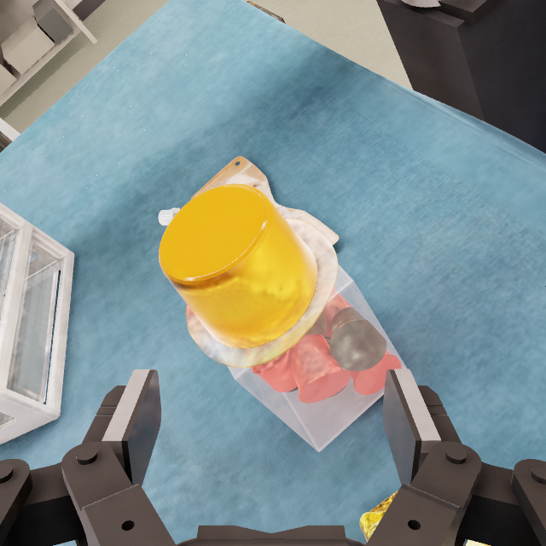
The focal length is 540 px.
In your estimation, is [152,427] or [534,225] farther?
[534,225]

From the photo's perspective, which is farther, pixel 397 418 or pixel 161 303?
pixel 161 303

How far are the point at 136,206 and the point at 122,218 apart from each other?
0.070 feet

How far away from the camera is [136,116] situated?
0.752m

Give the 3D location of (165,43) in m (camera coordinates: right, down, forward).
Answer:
(-0.165, -0.352, 0.832)

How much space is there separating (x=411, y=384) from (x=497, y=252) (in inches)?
9.38

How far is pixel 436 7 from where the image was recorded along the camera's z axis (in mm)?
539

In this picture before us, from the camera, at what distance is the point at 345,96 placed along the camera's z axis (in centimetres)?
54.1

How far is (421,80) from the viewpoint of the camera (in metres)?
0.670

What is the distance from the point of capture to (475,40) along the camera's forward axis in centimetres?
53.2

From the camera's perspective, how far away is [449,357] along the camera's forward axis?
1.140 ft

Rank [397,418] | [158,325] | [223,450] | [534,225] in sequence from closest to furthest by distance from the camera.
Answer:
[397,418] < [534,225] < [223,450] < [158,325]

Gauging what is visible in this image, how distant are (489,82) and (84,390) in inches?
20.27

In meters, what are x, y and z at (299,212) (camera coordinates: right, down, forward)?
(0.023, -0.054, 0.476)

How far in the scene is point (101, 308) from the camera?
0.562 m

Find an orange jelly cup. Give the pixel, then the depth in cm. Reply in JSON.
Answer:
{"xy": [215, 269], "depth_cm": 24.6}

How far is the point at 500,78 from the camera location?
0.575 meters

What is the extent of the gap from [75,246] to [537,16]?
56.5cm
